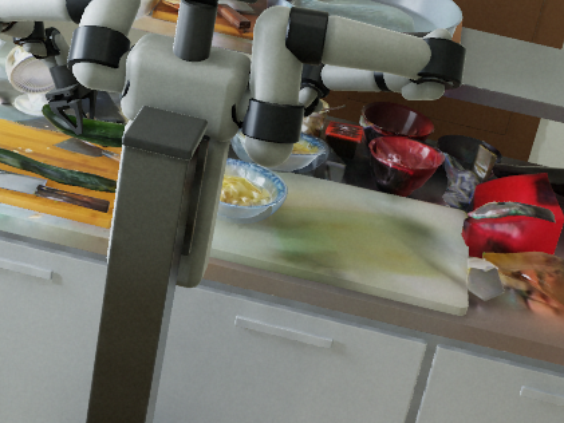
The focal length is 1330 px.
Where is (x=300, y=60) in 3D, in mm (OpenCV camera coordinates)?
(30, -240, 2121)

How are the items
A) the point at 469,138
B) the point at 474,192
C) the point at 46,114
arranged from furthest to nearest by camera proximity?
1. the point at 469,138
2. the point at 474,192
3. the point at 46,114

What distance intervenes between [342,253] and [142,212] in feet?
2.286

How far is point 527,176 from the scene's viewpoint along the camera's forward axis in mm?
2986

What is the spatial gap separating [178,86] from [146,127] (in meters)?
0.111

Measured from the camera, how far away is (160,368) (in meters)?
2.296

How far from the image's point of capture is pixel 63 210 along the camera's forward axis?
264.0cm

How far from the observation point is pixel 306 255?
2.652m

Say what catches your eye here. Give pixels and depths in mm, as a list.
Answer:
- silver cleaver (94, 204): 2648 mm

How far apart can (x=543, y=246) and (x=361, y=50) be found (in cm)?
88.6

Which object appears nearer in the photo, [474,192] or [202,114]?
[202,114]

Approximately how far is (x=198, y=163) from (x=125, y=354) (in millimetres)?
340

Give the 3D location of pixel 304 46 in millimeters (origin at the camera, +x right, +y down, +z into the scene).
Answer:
(36, -261, 2095)

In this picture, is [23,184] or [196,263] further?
[23,184]

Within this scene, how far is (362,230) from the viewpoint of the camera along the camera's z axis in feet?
9.141

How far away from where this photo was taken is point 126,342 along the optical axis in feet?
7.200

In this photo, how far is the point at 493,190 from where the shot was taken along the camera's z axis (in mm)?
2961

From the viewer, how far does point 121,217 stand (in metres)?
2.092
